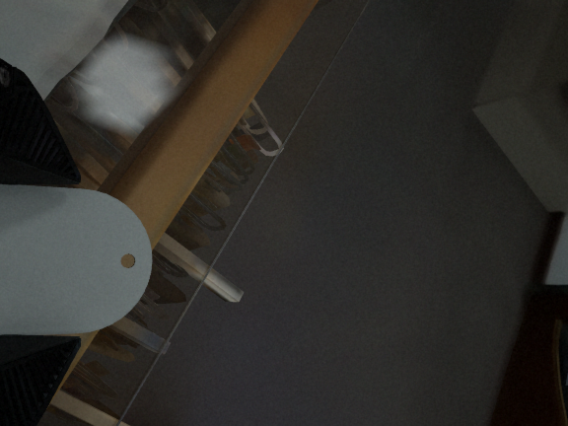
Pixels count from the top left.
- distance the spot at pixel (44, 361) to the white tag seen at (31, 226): 2.0 in
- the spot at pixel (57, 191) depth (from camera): 7.7 in
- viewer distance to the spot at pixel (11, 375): 5.7 in
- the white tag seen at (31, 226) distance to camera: 7.5 in
